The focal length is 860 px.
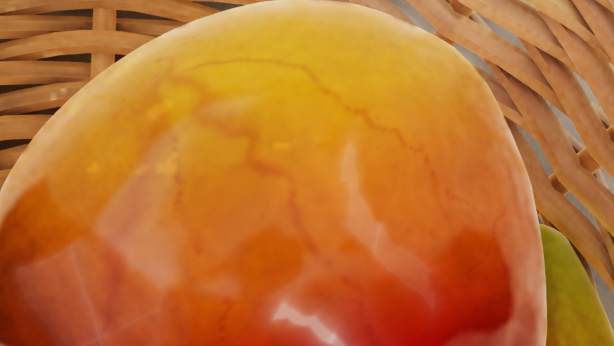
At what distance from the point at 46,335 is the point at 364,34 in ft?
0.12

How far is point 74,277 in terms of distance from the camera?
0.07 m

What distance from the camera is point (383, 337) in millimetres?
64

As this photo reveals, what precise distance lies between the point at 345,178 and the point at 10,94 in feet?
0.27

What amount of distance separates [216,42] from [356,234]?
2.0 centimetres

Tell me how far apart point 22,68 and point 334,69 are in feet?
0.25

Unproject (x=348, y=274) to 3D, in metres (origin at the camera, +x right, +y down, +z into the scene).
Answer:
(0.003, 0.007, 0.062)

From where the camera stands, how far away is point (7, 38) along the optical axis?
0.13m

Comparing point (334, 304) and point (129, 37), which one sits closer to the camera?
point (334, 304)

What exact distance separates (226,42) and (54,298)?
24 millimetres

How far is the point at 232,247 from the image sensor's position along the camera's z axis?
0.06 metres

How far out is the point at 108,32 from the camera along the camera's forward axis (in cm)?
13.1

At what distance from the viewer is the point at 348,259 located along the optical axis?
0.06 metres

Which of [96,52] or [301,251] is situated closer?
[301,251]

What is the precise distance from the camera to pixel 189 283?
0.203ft

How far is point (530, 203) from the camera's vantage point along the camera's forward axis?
0.08 meters

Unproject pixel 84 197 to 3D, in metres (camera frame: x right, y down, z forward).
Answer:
(-0.017, 0.002, 0.065)

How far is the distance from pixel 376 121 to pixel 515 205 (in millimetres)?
17

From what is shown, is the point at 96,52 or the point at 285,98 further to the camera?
the point at 96,52

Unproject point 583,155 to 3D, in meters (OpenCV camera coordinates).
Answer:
(0.039, -0.002, 0.122)

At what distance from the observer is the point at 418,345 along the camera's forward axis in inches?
2.54
